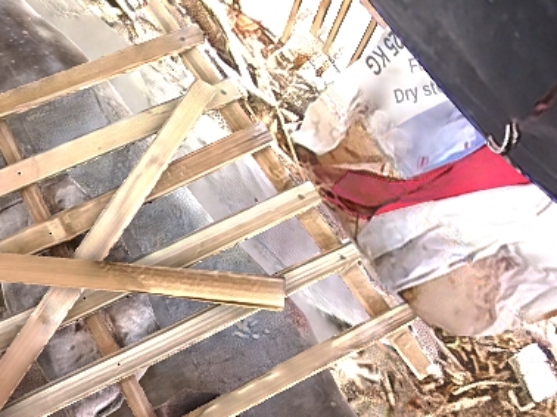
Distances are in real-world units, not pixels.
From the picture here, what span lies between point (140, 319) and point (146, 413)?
9.2cm

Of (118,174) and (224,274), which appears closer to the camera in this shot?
(224,274)

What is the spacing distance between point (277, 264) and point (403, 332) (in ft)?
1.47

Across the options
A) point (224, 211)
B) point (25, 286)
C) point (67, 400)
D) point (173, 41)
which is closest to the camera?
point (67, 400)

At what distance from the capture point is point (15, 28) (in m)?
0.88

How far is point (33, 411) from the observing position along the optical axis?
0.58 m

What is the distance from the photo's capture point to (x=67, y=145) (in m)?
0.70

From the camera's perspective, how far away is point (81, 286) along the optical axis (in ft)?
2.03

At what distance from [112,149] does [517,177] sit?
2.123 ft

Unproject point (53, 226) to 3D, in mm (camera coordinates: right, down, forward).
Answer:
(-221, 17, 658)

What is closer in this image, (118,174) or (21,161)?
(21,161)

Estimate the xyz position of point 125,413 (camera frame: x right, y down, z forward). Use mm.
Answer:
(-159, 213, 691)

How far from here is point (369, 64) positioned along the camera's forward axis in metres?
1.26

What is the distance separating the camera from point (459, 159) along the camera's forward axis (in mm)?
1126

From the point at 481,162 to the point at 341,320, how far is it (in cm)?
33.2

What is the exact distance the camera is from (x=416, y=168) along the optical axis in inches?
48.08

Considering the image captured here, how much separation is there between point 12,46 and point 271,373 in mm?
538

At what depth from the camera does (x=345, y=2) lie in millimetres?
1514

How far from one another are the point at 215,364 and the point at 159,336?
12.2cm

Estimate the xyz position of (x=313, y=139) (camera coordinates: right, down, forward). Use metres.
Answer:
(0.072, -0.145, 1.461)

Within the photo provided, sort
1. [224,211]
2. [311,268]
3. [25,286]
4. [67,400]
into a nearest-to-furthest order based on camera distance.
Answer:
[67,400] < [25,286] < [311,268] < [224,211]

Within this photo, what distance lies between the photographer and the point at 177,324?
0.65 meters

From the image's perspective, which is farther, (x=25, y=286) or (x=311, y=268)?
(x=311, y=268)
